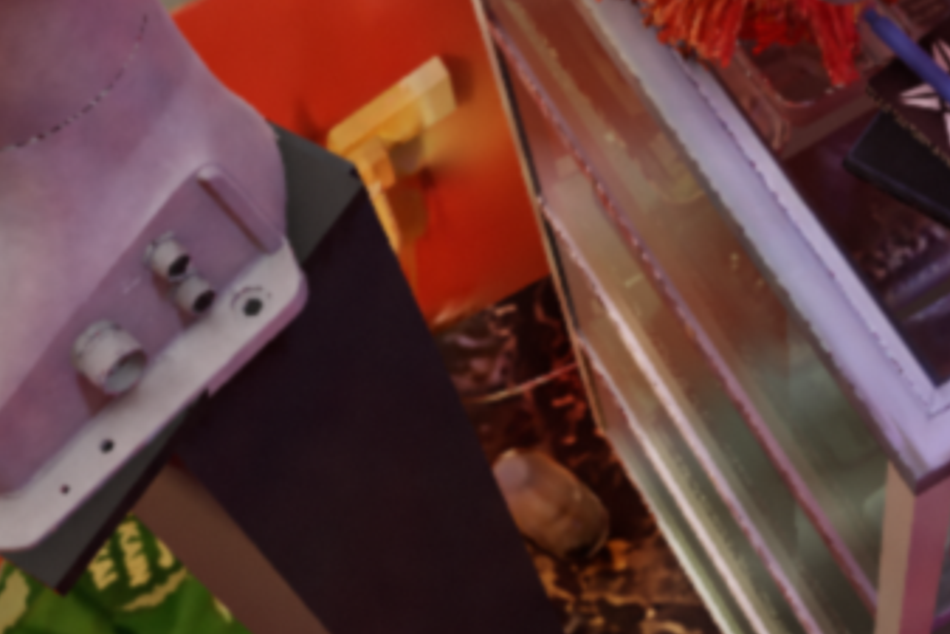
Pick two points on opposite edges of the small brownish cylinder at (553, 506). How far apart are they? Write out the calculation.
True size ≈ 12.9 cm
Opposite edges: (501, 455), (597, 550)
Apparent size = √((597 - 501)² + (550 - 455)²) = 135 px
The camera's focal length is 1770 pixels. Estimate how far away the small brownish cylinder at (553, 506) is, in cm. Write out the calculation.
Distance = focal length × true size / apparent size = 1770 × 12.9 / 135 = 169.1 cm
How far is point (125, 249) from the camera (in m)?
0.662
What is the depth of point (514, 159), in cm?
168.6
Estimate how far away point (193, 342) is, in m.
0.719
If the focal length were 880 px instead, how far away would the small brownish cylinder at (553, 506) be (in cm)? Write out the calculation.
Distance = focal length × true size / apparent size = 880 × 12.9 / 135 = 84.1 cm
